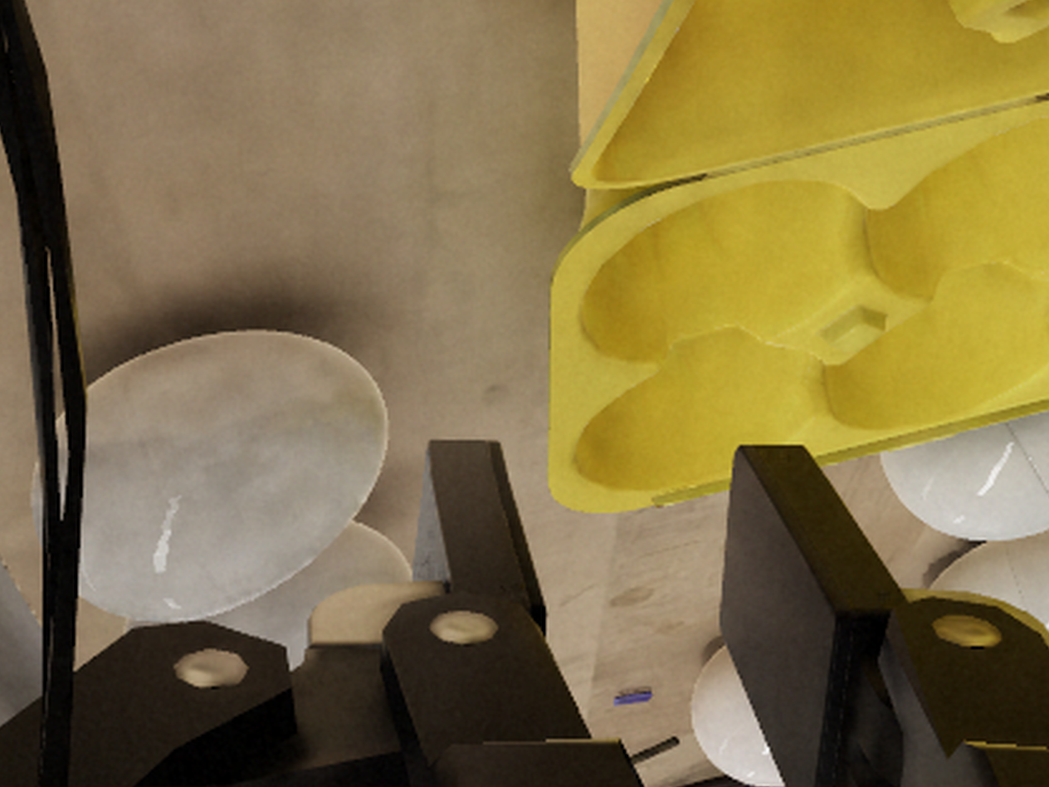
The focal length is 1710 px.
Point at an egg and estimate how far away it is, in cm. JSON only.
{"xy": [227, 428], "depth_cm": 26.9}
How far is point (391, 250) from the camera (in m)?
0.29
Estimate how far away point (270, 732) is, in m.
0.12
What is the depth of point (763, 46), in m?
0.23
